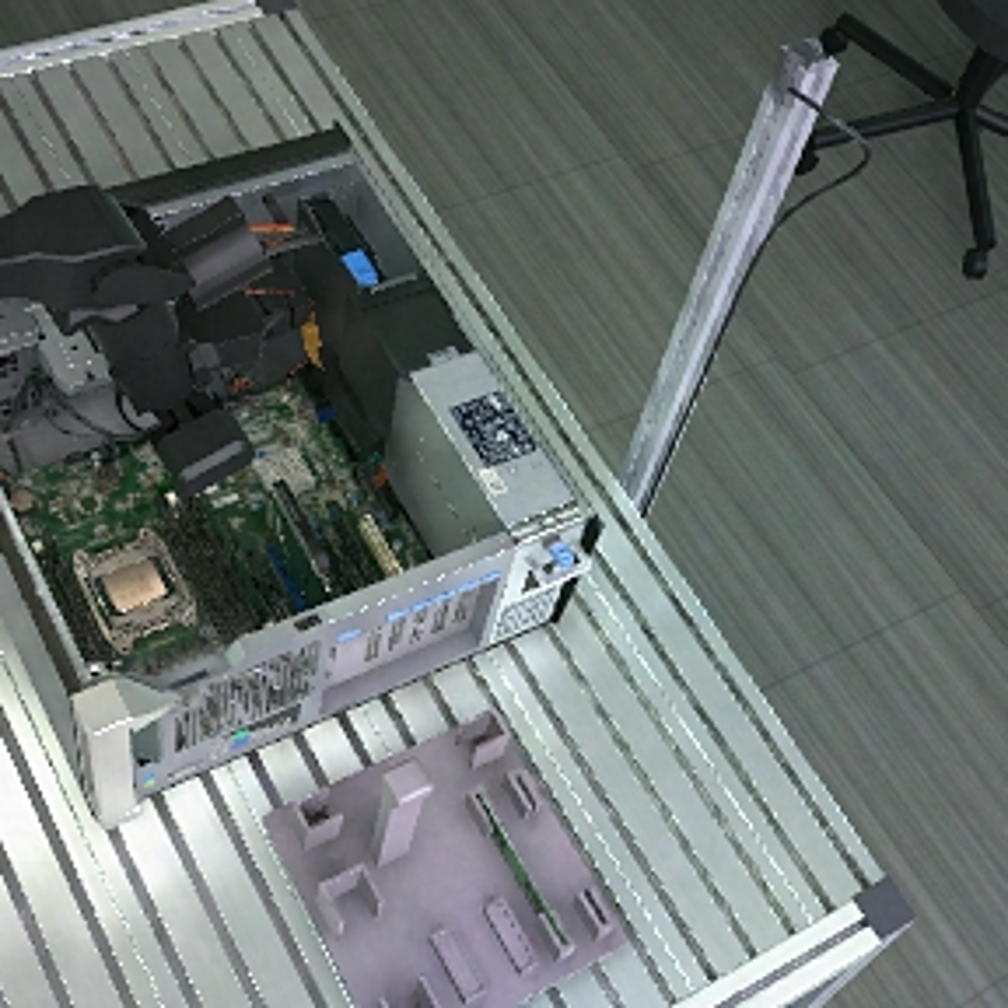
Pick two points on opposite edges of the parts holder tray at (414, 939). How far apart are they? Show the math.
True span: about 20.7 cm
Opposite edges: (325, 944), (559, 822)
Span in pixels = sqrt((559 - 325)^2 + (944 - 822)^2) = 264 px
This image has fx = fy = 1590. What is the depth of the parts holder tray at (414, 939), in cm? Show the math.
Depth = focal length * true span / span in pixels = 1590 * 20.7 / 264 = 124.7 cm
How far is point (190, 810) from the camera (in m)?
1.23
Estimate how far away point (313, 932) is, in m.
1.19
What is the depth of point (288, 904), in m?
1.20
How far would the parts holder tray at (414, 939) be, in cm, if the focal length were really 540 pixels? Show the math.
Depth = focal length * true span / span in pixels = 540 * 20.7 / 264 = 42.3 cm
